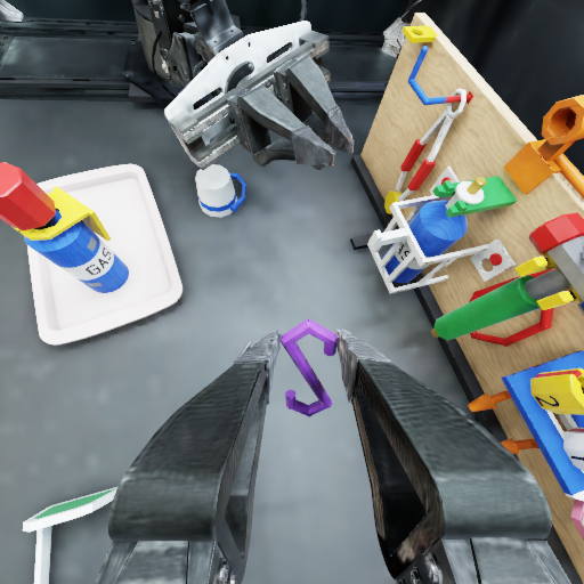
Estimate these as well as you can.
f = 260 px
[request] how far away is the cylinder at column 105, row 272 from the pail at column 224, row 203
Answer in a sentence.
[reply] The straight-line distance between the pail at column 224, row 203 and the cylinder at column 105, row 272 is 6.2 inches.
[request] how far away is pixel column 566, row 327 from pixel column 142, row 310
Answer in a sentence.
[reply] The straight-line distance between pixel column 142, row 310 and pixel column 566, row 327 is 15.1 inches.
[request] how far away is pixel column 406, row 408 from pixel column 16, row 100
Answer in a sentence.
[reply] The straight-line distance between pixel column 16, row 100 and pixel column 406, row 408 is 26.0 inches.
